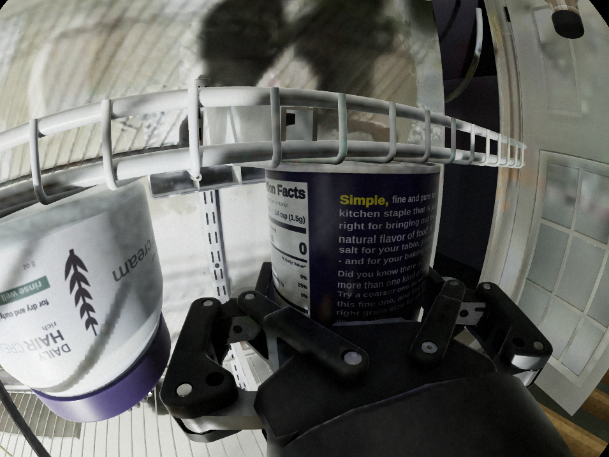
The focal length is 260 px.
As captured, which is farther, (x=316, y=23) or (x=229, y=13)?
(x=316, y=23)

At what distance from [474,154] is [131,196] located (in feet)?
0.580

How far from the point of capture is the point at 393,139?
0.097 meters

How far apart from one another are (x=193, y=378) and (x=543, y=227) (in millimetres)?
1367

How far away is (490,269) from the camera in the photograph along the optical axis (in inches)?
45.51

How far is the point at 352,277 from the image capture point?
9.4 cm

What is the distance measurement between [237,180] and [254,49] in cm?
23.5

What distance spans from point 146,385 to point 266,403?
0.206 feet

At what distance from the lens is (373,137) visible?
0.487m

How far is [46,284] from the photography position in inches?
1.68

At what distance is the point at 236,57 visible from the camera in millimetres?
333

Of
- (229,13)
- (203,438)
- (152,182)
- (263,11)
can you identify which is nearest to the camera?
(203,438)

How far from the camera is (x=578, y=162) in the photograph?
59.9cm

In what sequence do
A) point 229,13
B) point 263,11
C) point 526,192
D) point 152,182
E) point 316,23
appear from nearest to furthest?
point 152,182 < point 229,13 < point 263,11 < point 316,23 < point 526,192

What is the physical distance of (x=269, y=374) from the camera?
52.6 centimetres

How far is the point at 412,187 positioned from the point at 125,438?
804 millimetres

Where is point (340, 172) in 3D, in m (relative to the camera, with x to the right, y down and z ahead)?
(0.012, -0.019, 0.083)

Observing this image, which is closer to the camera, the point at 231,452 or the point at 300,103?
the point at 300,103

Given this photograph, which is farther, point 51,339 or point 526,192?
point 526,192

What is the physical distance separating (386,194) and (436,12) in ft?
6.527

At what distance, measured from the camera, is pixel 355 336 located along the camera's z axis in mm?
86

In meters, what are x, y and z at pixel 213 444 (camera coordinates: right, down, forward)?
(-0.254, 0.611, 0.516)

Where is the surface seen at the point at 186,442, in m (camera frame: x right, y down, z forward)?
(-0.317, 0.578, 0.473)
